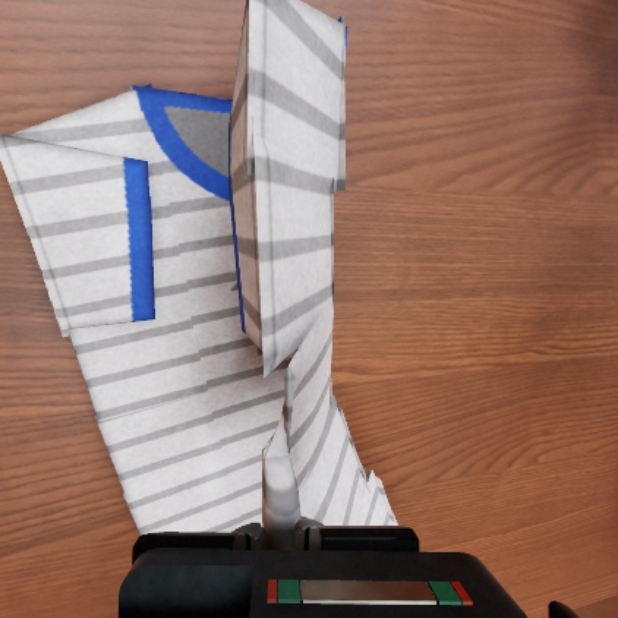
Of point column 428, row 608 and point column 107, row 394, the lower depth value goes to point column 428, row 608.
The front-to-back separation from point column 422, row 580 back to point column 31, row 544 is 21.3 centimetres.
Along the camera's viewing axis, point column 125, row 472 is 28.9 centimetres out.
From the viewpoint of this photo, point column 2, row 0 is 20.1 centimetres away.
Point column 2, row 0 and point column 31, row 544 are 36.0 centimetres apart.
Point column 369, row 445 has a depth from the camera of 36.7 centimetres.
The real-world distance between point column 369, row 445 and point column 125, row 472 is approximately 21.0 centimetres.
